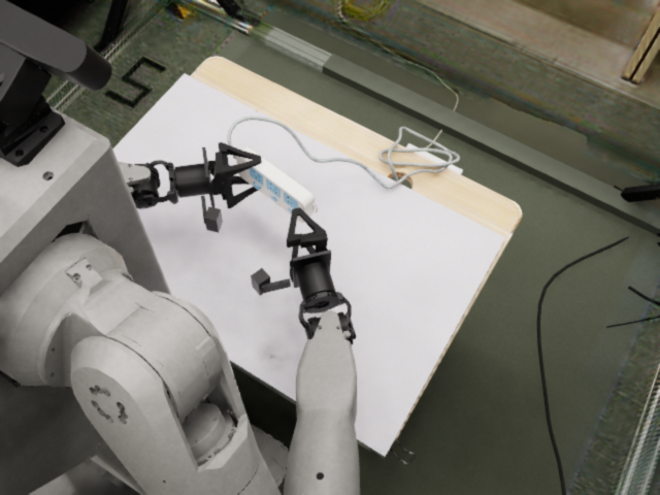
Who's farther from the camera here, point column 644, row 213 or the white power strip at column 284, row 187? Point column 644, row 213
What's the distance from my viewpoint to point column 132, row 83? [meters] 2.46 m
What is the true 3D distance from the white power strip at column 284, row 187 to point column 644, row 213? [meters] 1.42 m
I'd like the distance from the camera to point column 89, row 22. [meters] 2.59 m
